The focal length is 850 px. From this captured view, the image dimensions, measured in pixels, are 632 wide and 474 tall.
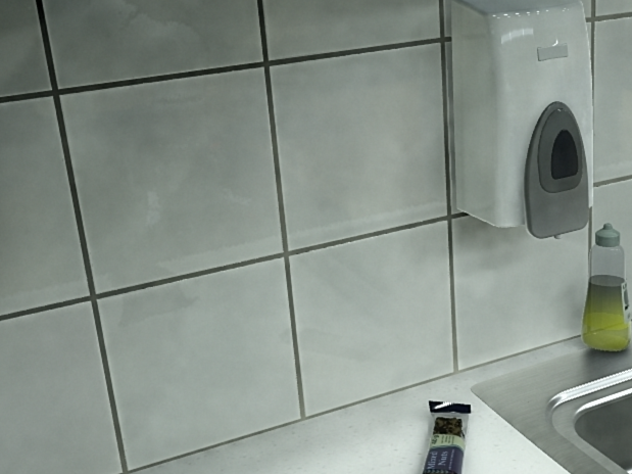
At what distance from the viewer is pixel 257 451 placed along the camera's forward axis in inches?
36.55

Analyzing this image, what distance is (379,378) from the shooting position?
1.00m

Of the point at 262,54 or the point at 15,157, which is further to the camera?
the point at 262,54

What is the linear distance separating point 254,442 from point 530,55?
50.6 centimetres

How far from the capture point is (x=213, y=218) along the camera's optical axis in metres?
0.87

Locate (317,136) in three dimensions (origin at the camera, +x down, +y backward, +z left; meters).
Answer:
(-0.105, -0.887, -0.001)

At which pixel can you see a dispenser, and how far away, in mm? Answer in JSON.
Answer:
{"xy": [569, 207], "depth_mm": 902}

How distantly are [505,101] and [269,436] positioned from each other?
444mm

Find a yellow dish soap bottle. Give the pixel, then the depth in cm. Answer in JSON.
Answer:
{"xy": [611, 306], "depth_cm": 103.5}

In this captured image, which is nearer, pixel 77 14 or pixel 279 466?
pixel 77 14

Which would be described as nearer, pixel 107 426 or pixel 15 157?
pixel 15 157

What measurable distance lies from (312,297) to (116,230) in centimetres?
22.8

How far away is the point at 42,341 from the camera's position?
0.83m

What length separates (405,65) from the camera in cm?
90.4

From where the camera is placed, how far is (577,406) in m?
0.96

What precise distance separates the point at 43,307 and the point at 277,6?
1.209ft

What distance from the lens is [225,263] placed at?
886mm

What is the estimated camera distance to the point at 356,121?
0.90 meters

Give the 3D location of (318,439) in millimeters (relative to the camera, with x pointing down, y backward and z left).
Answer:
(221, -938, -2)
